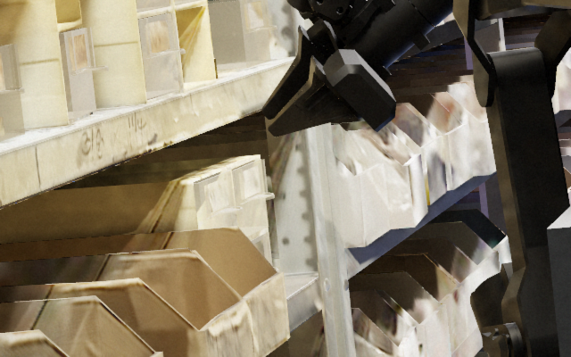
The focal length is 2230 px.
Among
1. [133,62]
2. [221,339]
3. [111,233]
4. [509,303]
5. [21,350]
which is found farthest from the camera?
[111,233]

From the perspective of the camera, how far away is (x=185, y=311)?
5.600 ft

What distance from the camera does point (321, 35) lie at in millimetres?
1840

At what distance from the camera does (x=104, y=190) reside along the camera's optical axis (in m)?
1.888

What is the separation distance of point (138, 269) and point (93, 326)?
0.183 m

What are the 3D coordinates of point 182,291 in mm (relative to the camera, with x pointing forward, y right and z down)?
(1706, -79, 86)

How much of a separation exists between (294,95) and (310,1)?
0.292ft

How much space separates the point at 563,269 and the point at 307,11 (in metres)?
0.629

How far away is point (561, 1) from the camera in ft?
4.450

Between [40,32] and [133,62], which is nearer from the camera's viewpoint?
[40,32]

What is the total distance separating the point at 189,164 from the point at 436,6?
33.1 centimetres

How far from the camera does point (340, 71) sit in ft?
5.670

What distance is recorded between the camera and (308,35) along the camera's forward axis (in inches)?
72.86

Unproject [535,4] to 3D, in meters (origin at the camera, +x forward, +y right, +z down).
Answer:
(1.412, 0.158, -0.110)

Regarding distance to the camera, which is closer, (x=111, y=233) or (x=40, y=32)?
(x=40, y=32)

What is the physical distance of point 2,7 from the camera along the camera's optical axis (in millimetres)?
1605

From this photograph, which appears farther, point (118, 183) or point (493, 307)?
point (118, 183)

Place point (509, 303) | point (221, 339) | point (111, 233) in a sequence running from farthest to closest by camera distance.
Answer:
1. point (111, 233)
2. point (221, 339)
3. point (509, 303)

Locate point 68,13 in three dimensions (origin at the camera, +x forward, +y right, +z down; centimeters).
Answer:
(168.8, -16.4, -12.5)

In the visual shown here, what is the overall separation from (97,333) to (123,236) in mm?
349

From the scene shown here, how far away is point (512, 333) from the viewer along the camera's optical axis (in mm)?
1503

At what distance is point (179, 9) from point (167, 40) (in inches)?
1.74

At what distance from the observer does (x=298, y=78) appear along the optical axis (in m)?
1.845
